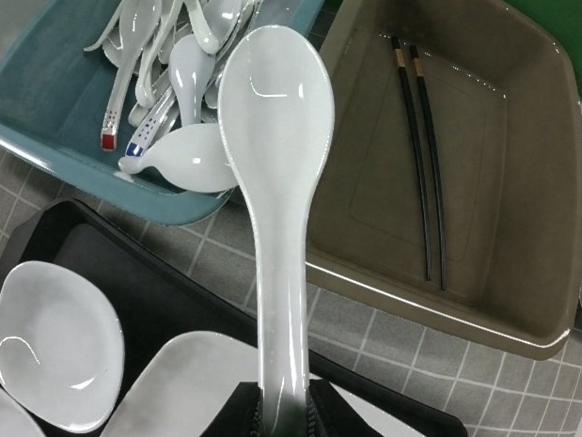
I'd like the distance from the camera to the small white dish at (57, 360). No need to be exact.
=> 20cm
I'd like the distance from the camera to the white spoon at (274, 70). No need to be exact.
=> 12cm
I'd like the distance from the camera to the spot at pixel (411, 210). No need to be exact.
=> 26cm
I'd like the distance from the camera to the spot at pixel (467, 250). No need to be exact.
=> 25cm
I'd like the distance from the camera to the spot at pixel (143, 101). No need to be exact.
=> 22cm
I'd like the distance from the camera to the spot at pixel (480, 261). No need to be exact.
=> 25cm
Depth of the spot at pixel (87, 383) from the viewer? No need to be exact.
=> 20cm
